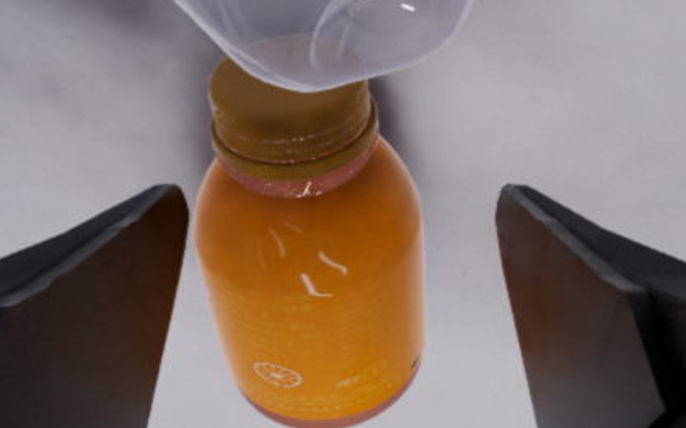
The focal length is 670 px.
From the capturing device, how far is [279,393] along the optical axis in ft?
0.633

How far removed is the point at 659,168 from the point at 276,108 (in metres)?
0.144

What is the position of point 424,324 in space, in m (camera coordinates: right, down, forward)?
(0.025, 0.034, 0.208)

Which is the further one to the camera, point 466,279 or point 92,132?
point 466,279

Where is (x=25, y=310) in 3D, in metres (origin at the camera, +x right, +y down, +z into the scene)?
(-0.039, 0.012, 0.085)

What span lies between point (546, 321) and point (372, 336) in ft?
0.227

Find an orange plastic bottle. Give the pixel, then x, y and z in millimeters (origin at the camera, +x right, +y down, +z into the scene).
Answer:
(328,339), at (-4, 32, 174)

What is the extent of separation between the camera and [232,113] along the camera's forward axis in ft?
0.481

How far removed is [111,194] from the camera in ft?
0.733

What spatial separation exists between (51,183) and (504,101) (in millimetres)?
146

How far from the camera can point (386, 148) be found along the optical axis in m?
0.176

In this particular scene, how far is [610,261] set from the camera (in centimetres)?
9.5

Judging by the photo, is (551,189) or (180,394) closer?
(551,189)

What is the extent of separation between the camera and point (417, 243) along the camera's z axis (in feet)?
0.588

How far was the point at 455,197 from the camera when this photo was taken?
0.230 meters

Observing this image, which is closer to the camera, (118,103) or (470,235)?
(118,103)

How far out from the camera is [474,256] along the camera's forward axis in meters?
0.252
